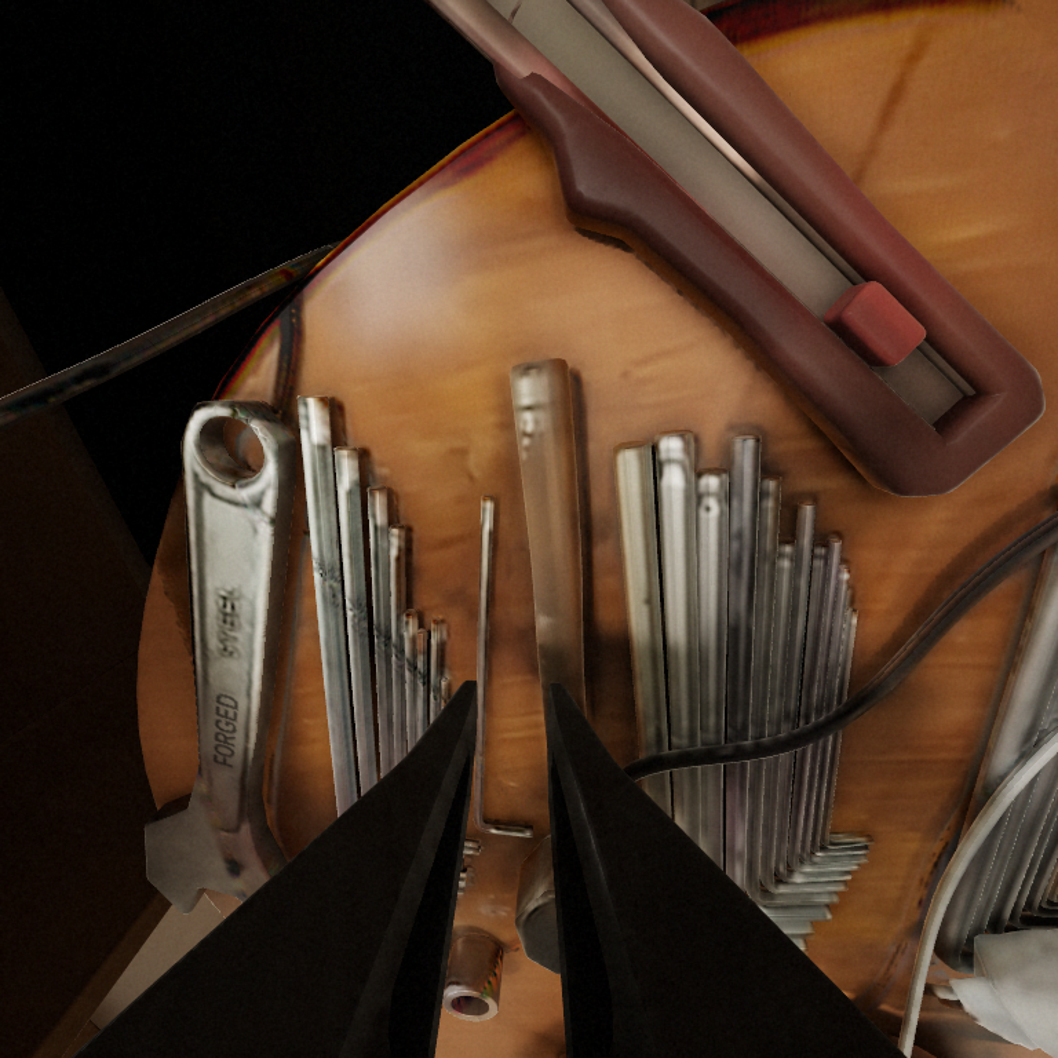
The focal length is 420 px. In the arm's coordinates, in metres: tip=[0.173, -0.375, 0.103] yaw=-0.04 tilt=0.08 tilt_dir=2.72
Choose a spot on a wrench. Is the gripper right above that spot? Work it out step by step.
Wrench: pixel (232, 838)
Where the gripper would land: (524, 617)
Offset right in the image ≈ -0.115 m
Offset up in the image ≈ -0.107 m
Image right, in the arm's axes = (cos(yaw), sin(yaw)) = (cos(-0.04), sin(-0.04)) = (0.999, -0.040)
Image up, in the arm's axes = (-sin(yaw), cos(yaw)) = (0.040, 0.999)
Move = offset right × image right + offset up × image up = -0.115 × (0.999, -0.040) + (-0.107) × (0.040, 0.999) = (-0.119, -0.102) m
Goal = tip + move = (0.173, -0.375) + (-0.119, -0.102) = (0.054, -0.477) m
Distance to move = √((-0.119)² + (-0.102)²) = 0.157 m
Lined up (within 0.02 m)? 0.157 ≥ 0.02, so no
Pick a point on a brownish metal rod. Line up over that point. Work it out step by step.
Brownish metal rod: pixel (537, 409)
Where the gripper would land: (524, 617)
Offset right in the image ≈ 0.002 m
Offset up in the image ≈ 0.067 m
Image right, in the arm's axes = (cos(yaw), sin(yaw)) = (cos(-0.04), sin(-0.04)) = (0.999, -0.040)
Image up, in the arm's axes = (-sin(yaw), cos(yaw)) = (0.040, 0.999)
Move = offset right × image right + offset up × image up = 0.002 × (0.999, -0.040) + 0.067 × (0.040, 0.999) = (0.005, 0.067) m
Goal = tip + move = (0.173, -0.375) + (0.005, 0.067) = (0.178, -0.308) m
Distance to move = √(0.005² + 0.067²) = 0.067 m
Lined up before the move (within 0.02 m)? 0.067 ≥ 0.02, so no
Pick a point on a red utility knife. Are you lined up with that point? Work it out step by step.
Red utility knife: pixel (930, 401)
Where the gripper would land: (524, 617)
Offset right in the image ≈ 0.095 m
Offset up in the image ≈ 0.073 m
Image right, in the arm's axes = (cos(yaw), sin(yaw)) = (cos(-0.04), sin(-0.04)) = (0.999, -0.040)
Image up, in the arm's axes = (-sin(yaw), cos(yaw)) = (0.040, 0.999)
Move = offset right × image right + offset up × image up = 0.095 × (0.999, -0.040) + 0.073 × (0.040, 0.999) = (0.098, 0.069) m
Goal = tip + move = (0.173, -0.375) + (0.098, 0.069) = (0.271, -0.306) m
Distance to move = √(0.098² + 0.069²) = 0.120 m
Lined up (within 0.02 m)? 0.120 ≥ 0.02, so no
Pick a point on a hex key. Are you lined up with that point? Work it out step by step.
Hex key: pixel (520, 830)
Where the gripper would land: (524, 617)
Offset right in the image ≈ 0.002 m
Offset up in the image ≈ -0.098 m
Image right, in the arm's axes = (cos(yaw), sin(yaw)) = (cos(-0.04), sin(-0.04)) = (0.999, -0.040)
Image up, in the arm's axes = (-sin(yaw), cos(yaw)) = (0.040, 0.999)
Move = offset right × image right + offset up × image up = 0.002 × (0.999, -0.040) + (-0.098) × (0.040, 0.999) = (-0.002, -0.098) m
Goal = tip + move = (0.173, -0.375) + (-0.002, -0.098) = (0.171, -0.473) m
Distance to move = √((-0.002)² + (-0.098)²) = 0.098 m
Lined up (within 0.02 m)? 0.098 ≥ 0.02, so no
